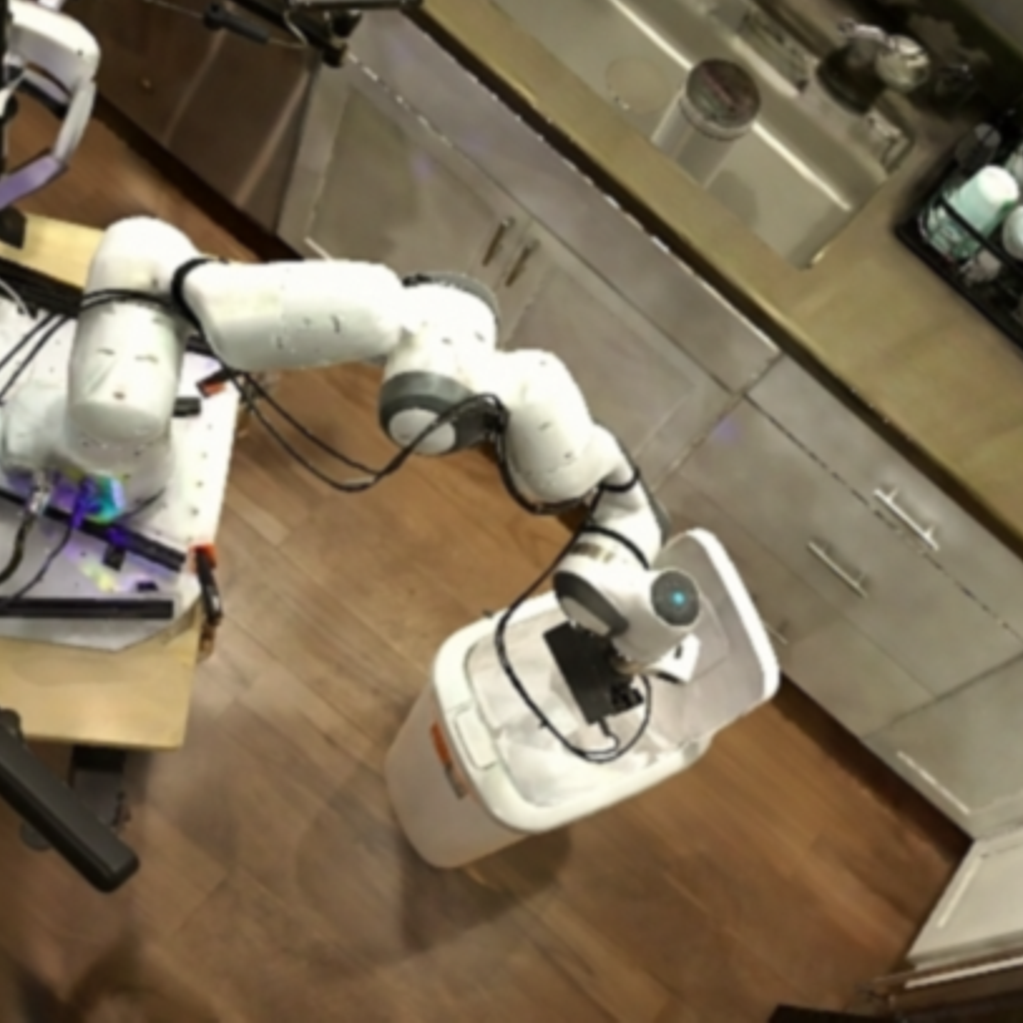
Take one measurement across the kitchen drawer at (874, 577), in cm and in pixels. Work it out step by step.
True span ≈ 60.1 cm
Edges: (708, 430), (986, 676)
Apparent span = √((986 - 708)² + (676 - 430)²) = 371 px
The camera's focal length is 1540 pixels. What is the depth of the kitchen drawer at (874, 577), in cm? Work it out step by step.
Depth = focal length × true span / apparent span = 1540 × 60.1 / 371 = 249.5 cm
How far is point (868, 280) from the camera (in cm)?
228.7
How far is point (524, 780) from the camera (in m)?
2.213
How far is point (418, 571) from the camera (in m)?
2.840
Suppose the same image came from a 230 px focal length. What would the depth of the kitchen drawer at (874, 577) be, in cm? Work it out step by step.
Depth = focal length × true span / apparent span = 230 × 60.1 / 371 = 37.3 cm
